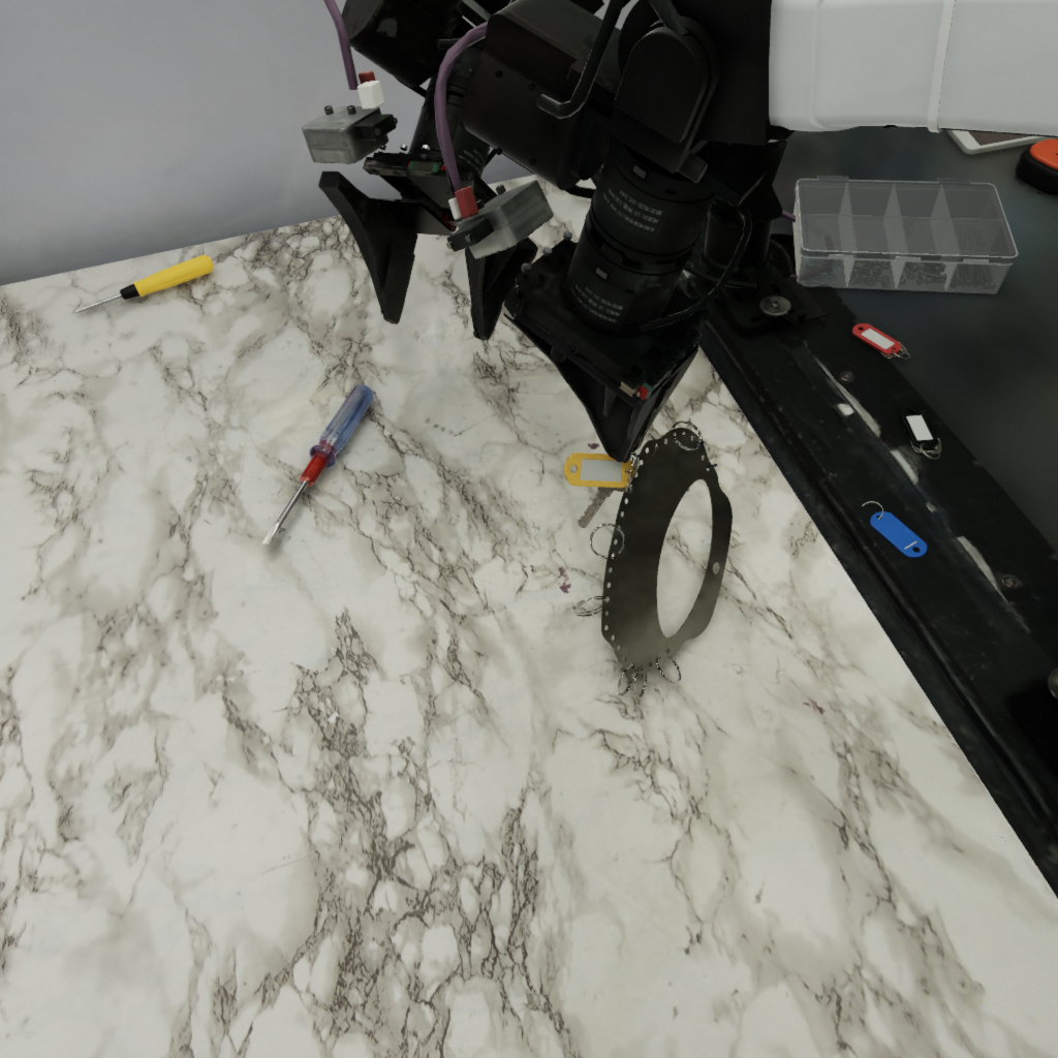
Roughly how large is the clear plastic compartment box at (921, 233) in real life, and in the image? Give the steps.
Physical size ≈ 20.6 cm
Opposite edges: (793, 228), (1013, 237)
Size in the image = √((1013 - 793)² + (237 - 228)²) = 220 px
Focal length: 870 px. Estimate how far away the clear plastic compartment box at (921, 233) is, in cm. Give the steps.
Depth = focal length × physical size / size in the image = 870 × 20.6 / 220 = 81.5 cm
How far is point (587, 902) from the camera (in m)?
0.53
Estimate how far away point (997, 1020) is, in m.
0.48
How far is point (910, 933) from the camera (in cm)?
50.8
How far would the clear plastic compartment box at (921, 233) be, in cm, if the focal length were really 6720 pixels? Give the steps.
Depth = focal length × physical size / size in the image = 6720 × 20.6 / 220 = 629.2 cm
